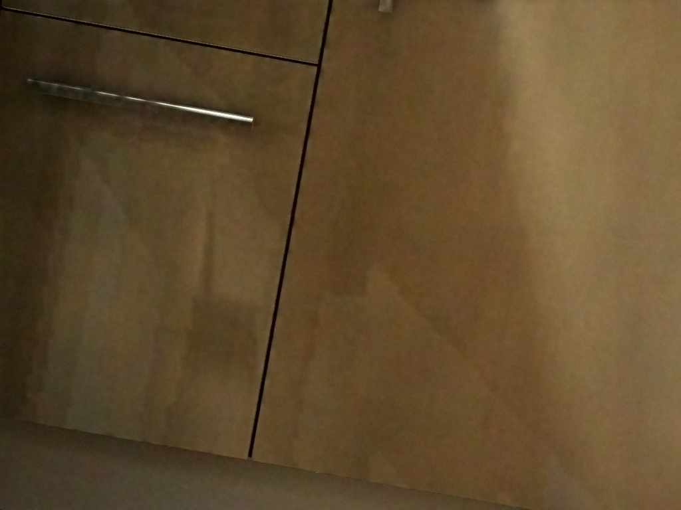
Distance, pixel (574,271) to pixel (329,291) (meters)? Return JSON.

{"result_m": 0.22}

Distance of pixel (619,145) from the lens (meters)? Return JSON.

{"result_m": 1.67}

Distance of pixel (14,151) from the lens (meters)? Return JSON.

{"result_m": 1.66}

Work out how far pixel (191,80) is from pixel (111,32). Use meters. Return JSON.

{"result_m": 0.08}

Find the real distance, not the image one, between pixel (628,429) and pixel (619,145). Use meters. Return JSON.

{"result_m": 0.25}

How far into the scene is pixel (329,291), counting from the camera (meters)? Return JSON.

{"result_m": 1.67}

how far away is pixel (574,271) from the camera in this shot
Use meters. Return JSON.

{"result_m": 1.67}

